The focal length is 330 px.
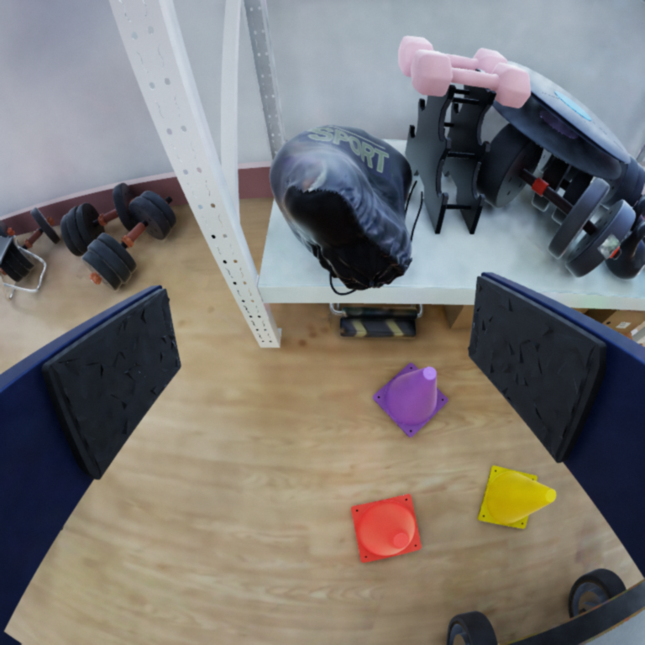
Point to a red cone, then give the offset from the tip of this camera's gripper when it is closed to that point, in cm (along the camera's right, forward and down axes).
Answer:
(383, 540), offset (10.2, 37.6, 36.4)

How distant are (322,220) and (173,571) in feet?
2.533

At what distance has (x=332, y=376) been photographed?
2.484 feet

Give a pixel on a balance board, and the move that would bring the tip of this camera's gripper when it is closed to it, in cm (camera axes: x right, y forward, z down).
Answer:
[546, 89], offset (46.1, 36.4, -48.1)

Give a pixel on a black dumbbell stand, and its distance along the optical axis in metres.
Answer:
[431,162], 0.578 metres

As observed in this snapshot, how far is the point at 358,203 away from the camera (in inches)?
16.13

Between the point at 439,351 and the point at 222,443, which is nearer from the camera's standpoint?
the point at 222,443

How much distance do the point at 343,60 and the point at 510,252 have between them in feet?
1.999

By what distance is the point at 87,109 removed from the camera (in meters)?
0.700

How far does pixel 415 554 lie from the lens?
554 millimetres

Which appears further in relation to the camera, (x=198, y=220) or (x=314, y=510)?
(x=314, y=510)

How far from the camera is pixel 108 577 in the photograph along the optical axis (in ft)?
1.702

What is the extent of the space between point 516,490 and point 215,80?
119.2cm

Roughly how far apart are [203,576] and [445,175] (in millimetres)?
1066

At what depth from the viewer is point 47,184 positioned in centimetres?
93.0

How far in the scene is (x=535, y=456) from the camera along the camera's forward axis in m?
0.627

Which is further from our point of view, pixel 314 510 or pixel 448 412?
pixel 448 412

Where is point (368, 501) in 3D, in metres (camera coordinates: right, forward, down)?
(0.095, 0.619, 0.372)

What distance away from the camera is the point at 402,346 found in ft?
2.573

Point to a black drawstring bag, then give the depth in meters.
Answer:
(318, 200), 0.386 meters

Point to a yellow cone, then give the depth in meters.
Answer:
[511,498], 0.521 meters

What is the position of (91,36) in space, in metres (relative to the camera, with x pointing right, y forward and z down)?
(-0.619, 0.495, -0.766)

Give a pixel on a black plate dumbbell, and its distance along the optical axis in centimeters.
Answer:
(507,179), 54.4 centimeters
